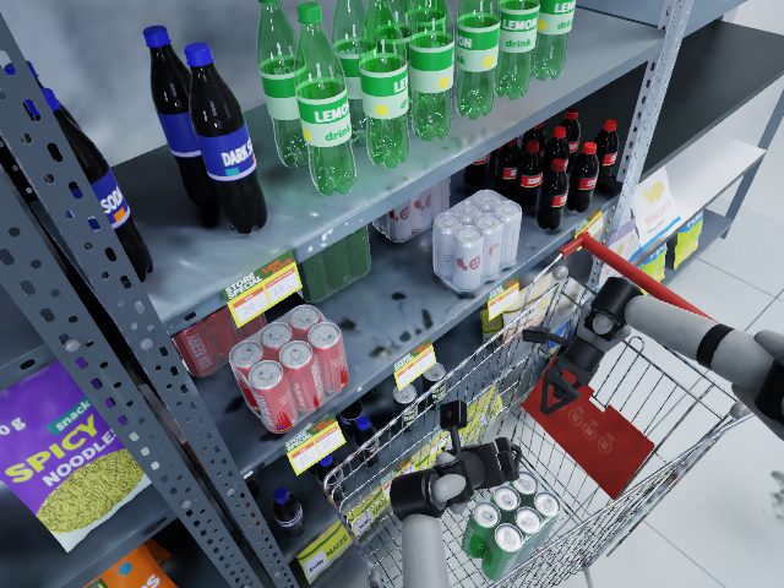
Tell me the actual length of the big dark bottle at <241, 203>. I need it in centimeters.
About 21 cm, I think.

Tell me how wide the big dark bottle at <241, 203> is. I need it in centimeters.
My estimate is 6 cm.

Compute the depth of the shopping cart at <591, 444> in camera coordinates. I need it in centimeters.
It's 114 cm away.

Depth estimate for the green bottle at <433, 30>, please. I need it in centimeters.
About 76 cm.

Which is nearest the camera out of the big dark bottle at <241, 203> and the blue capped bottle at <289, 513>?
Looks like the big dark bottle.

